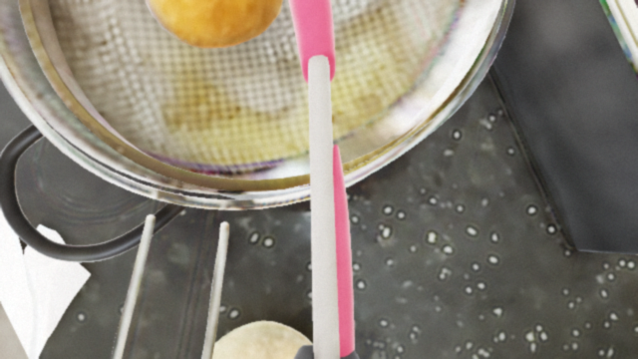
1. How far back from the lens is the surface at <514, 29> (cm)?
28.5
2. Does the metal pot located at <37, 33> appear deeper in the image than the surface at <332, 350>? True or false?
true
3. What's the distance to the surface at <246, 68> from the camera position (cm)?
28.1
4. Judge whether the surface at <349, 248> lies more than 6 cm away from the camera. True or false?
true
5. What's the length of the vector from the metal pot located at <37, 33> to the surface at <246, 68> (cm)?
10.9
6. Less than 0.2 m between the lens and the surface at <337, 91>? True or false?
false
